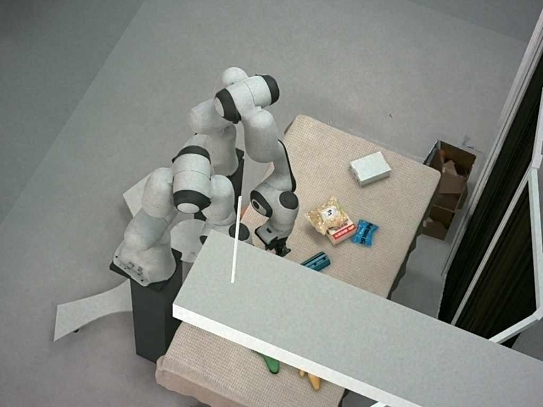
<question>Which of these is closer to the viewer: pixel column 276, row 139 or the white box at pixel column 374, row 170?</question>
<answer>pixel column 276, row 139</answer>
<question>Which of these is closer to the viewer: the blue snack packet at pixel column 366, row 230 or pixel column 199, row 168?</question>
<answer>pixel column 199, row 168</answer>
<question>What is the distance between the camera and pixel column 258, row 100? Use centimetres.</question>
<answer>361</answer>
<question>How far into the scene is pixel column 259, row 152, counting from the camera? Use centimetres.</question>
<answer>365</answer>
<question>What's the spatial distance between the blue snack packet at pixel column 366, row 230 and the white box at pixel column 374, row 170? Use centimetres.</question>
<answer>25</answer>
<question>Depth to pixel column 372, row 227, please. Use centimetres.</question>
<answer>415</answer>
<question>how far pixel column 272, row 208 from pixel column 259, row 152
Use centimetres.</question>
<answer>24</answer>
